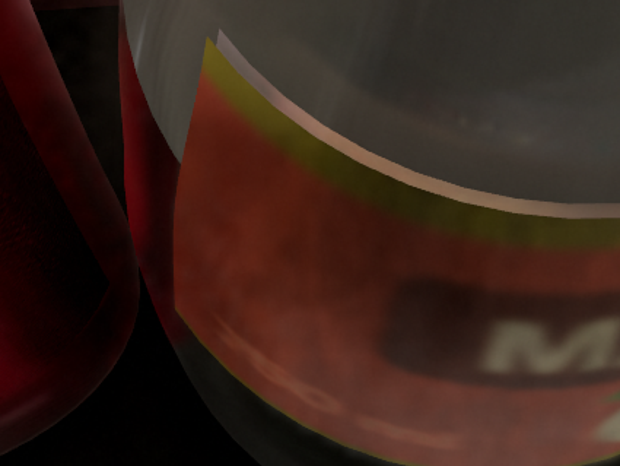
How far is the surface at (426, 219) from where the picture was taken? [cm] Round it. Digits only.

7

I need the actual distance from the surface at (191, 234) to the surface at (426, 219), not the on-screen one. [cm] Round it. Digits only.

3

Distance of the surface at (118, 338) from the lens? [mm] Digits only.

187

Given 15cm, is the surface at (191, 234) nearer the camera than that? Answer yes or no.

yes

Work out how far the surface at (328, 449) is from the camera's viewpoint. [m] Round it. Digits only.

0.12

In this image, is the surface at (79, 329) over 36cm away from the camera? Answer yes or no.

no

